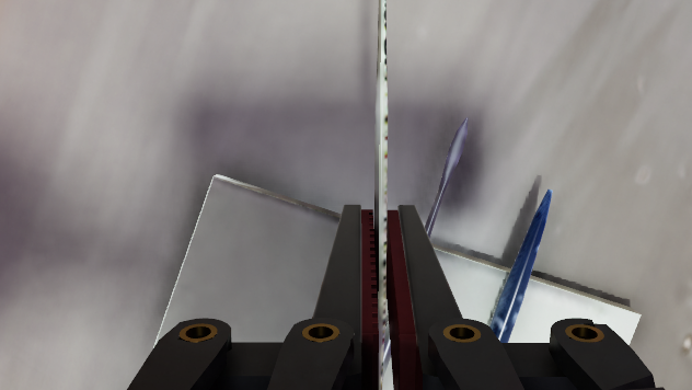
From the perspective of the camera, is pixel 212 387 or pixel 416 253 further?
pixel 416 253

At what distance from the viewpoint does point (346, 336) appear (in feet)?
0.395

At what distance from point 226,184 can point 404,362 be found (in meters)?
0.127

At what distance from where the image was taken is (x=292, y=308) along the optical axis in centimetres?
25.1

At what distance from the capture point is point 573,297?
25.2cm

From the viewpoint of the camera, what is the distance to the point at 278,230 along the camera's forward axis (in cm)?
24.8

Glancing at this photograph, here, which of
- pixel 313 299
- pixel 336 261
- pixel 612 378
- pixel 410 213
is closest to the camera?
pixel 612 378

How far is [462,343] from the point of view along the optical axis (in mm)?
118

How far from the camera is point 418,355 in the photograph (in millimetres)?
126

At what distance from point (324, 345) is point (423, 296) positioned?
0.110 ft

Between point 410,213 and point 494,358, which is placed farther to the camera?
point 410,213

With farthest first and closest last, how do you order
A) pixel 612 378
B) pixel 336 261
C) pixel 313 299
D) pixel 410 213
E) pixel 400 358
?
pixel 313 299, pixel 410 213, pixel 336 261, pixel 400 358, pixel 612 378

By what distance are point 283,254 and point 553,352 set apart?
139 mm

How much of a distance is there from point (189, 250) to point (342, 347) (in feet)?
0.462

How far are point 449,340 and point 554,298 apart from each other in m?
0.144

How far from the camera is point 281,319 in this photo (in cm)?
25.1

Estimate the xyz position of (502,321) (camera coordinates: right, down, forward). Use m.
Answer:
(0.050, 0.041, 0.245)

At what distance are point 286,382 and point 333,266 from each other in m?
0.053

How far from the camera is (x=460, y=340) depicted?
0.119 metres

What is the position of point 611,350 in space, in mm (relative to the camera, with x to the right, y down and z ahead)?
(41, 24, 116)

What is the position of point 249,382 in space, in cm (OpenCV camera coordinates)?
(-1.5, 2.9, 11.9)

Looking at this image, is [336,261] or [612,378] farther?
[336,261]

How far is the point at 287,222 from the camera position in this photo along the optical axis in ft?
0.814
